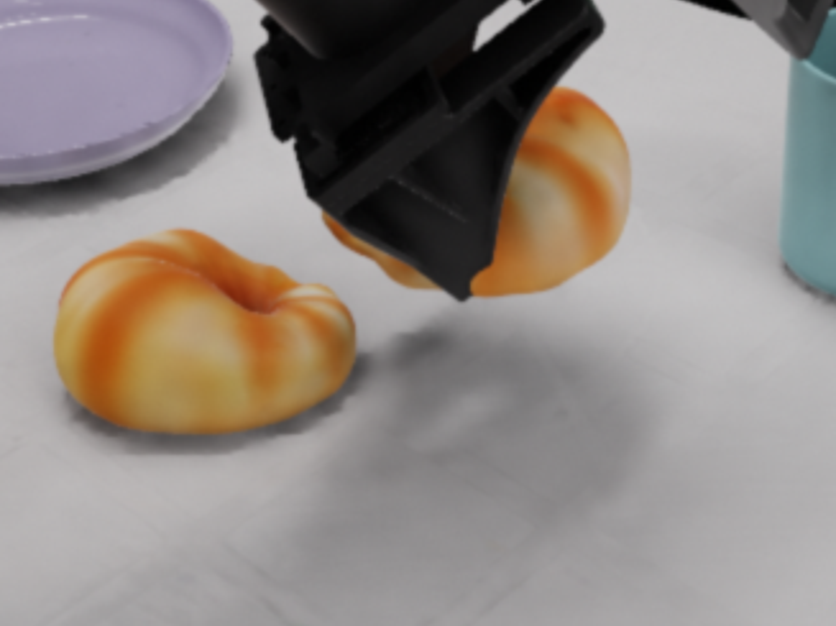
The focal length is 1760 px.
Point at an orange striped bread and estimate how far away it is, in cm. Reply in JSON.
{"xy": [205, 353], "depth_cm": 62.3}
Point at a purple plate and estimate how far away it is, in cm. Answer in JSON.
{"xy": [113, 83], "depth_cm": 87.1}
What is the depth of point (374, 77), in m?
0.51
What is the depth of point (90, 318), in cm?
63.2
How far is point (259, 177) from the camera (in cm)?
79.4
